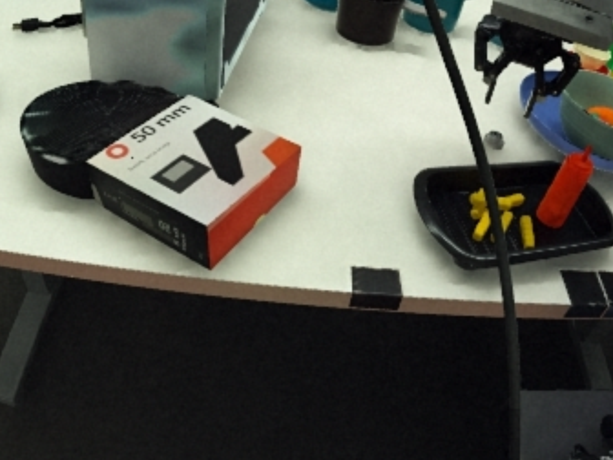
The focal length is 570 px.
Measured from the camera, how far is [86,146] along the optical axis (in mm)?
567

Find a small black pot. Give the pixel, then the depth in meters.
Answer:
[362,15], 0.862 meters

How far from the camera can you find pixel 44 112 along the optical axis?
0.60 metres

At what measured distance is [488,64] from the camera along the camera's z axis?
0.67m

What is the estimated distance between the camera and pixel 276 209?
0.61 meters

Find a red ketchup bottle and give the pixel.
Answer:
(579, 167)

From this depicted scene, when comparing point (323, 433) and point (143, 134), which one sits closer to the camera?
point (143, 134)

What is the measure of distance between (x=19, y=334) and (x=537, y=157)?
1.14 metres

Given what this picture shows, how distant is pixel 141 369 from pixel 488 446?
0.84 metres

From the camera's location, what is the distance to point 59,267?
536 millimetres

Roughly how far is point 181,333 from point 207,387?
0.17m

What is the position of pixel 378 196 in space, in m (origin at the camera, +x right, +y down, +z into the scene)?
(0.082, -0.038, 0.645)

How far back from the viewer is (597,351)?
1.33m

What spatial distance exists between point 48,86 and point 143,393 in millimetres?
775

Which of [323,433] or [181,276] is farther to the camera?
[323,433]

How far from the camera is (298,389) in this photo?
51.40 inches

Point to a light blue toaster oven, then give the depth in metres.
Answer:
(148, 39), 0.641 metres

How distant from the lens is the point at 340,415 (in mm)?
1269

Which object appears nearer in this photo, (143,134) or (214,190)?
(214,190)

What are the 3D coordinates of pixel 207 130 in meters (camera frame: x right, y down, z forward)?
(-0.108, -0.107, 0.602)
